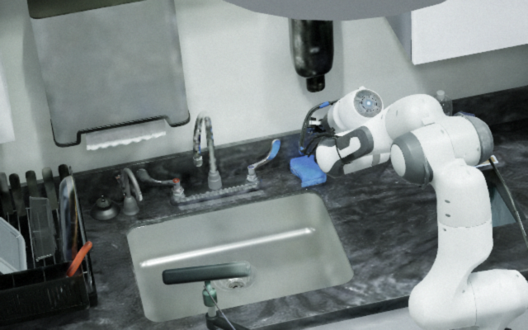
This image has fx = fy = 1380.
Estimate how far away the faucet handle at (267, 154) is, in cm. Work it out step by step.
Actual size ≈ 12.2 cm
Edges: (249, 174), (280, 142)
Size in the image = √((280 − 249)² + (174 − 142)²) = 45 px
Distance from the camera = focal length × actual size / size in the image = 1380 × 12.2 / 45 = 374.1 cm
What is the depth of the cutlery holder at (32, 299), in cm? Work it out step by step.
Actual size ≈ 12.1 cm
Edges: (35, 268), (45, 317)
Size in the image = √((45 − 35)² + (317 − 268)²) = 50 px
Distance from the camera = focal length × actual size / size in the image = 1380 × 12.1 / 50 = 334.0 cm
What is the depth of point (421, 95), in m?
2.90
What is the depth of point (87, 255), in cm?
332.3
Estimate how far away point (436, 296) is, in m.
2.84
